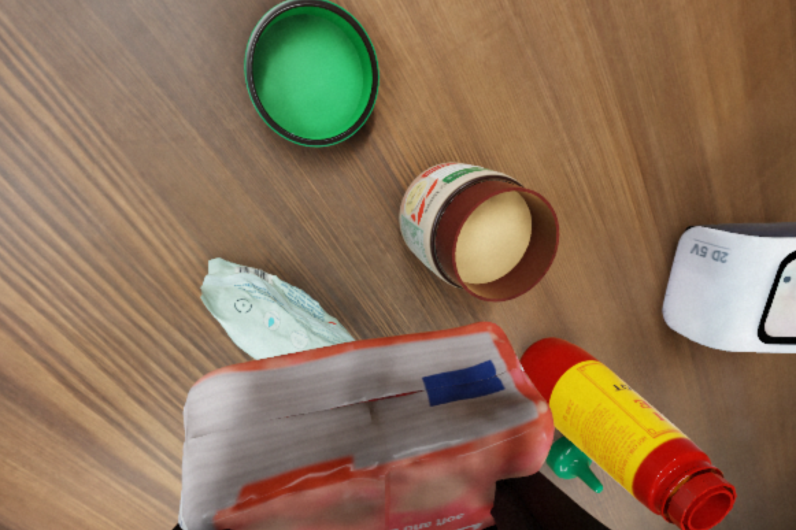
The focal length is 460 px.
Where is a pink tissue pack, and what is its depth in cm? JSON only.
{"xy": [384, 484], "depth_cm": 6.4}
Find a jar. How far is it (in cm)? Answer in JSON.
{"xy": [499, 245], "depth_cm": 25.3}
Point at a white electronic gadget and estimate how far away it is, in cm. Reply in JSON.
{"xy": [792, 314], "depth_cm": 34.9}
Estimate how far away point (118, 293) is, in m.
0.269
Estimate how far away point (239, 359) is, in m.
0.305
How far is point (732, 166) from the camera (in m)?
0.350
